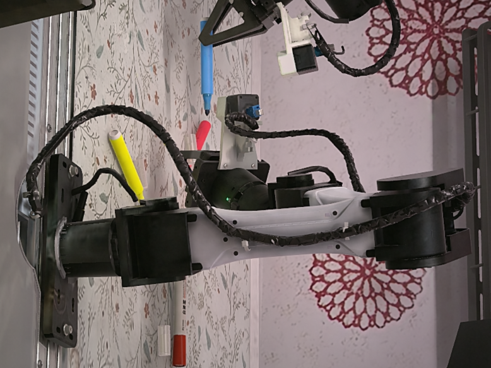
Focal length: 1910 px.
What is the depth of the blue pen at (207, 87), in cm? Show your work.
Real size: about 8.7 cm
Edges: (207, 46), (207, 115)
Size in the image = 115 - 46 = 69 px
Depth = focal length * real size / size in the image = 1910 * 8.7 / 69 = 240.8 cm
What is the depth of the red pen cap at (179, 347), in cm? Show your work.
Real size: about 4.1 cm
Edges: (179, 334), (179, 367)
Size in the image = 367 - 334 = 33 px
Depth = focal length * real size / size in the image = 1910 * 4.1 / 33 = 237.3 cm
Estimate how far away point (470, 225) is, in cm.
262.0
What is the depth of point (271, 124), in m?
2.871
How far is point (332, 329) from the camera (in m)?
2.758
